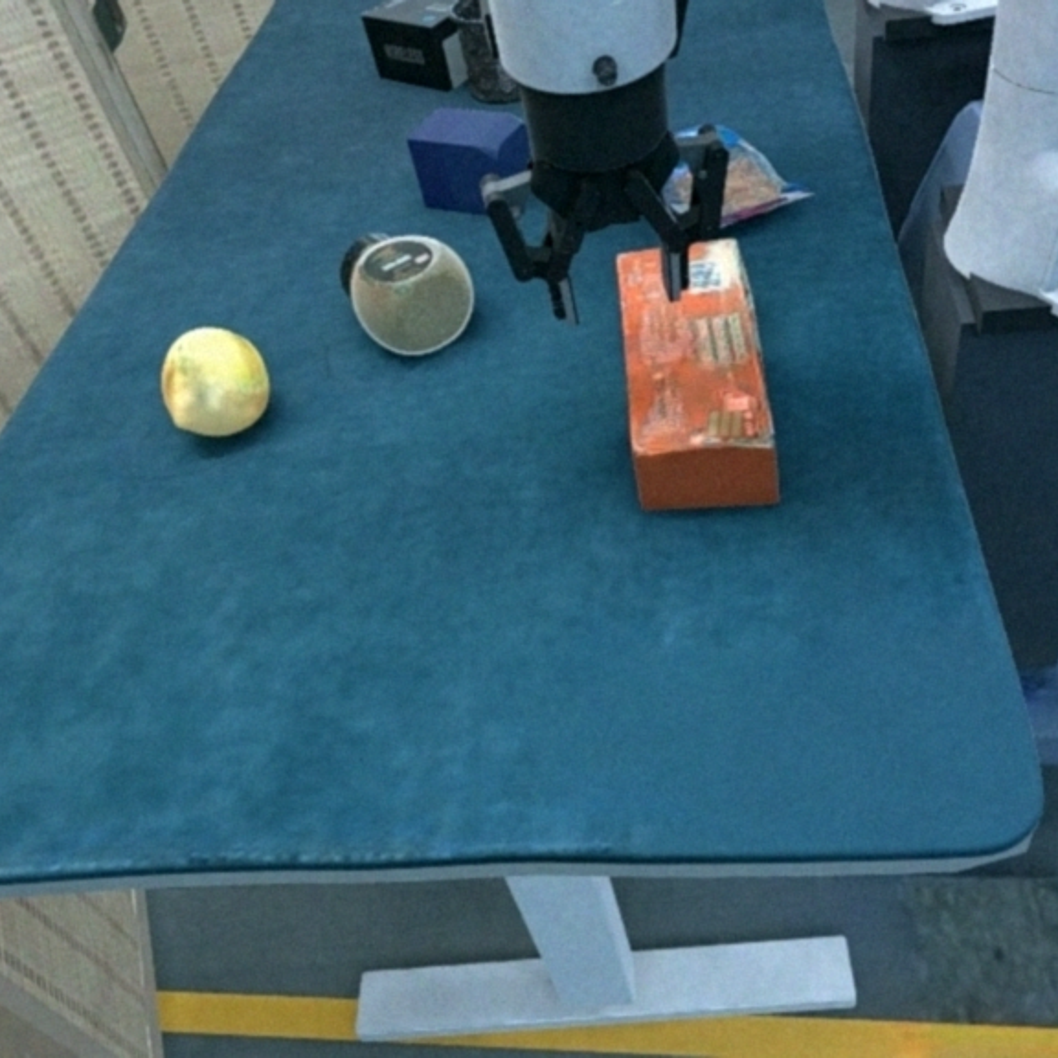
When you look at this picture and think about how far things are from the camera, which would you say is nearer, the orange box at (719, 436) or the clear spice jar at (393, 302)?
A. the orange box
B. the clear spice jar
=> A.
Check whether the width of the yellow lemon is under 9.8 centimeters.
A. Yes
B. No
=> A.
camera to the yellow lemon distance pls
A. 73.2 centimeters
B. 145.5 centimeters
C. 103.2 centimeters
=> A.
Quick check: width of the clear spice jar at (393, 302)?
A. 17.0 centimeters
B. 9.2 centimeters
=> B.
